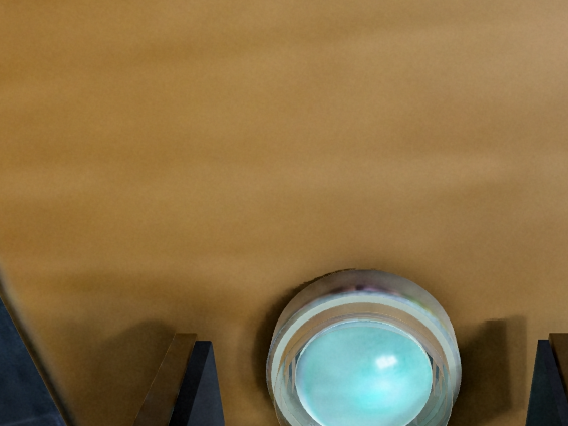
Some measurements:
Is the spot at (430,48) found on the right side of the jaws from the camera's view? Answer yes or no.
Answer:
yes
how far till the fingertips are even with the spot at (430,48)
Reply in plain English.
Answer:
2.3 cm forward.
